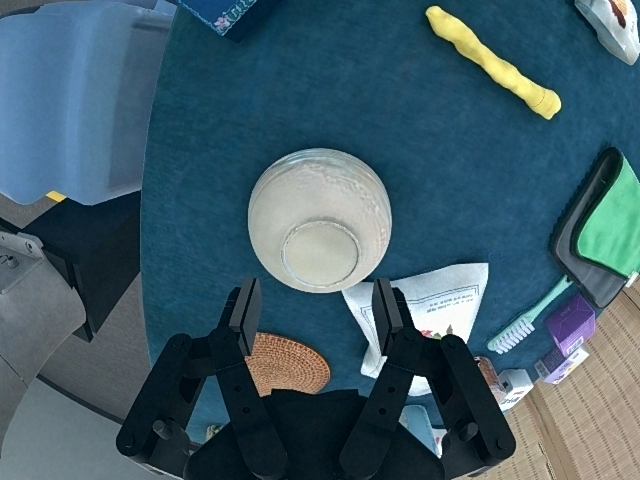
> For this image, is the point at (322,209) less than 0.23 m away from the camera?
Yes
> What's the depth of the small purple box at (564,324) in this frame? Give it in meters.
Looks like 0.280 m.
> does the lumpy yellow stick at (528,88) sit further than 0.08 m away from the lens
Yes
